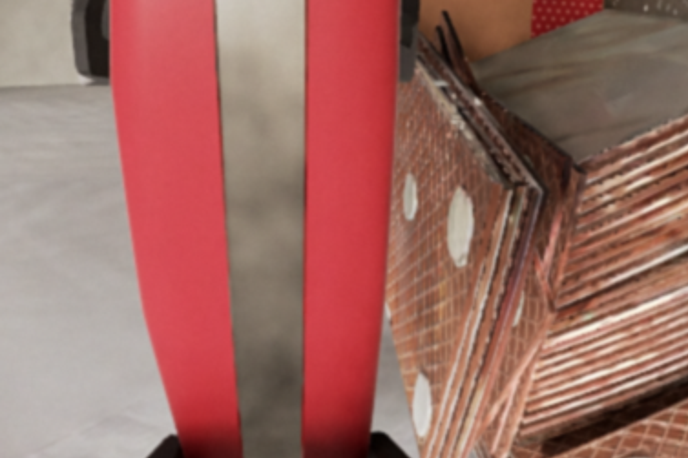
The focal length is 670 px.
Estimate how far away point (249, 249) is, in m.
0.073
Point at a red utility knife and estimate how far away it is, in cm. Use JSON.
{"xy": [267, 30], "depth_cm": 6.2}
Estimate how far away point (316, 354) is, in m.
0.082
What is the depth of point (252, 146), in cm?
6.8
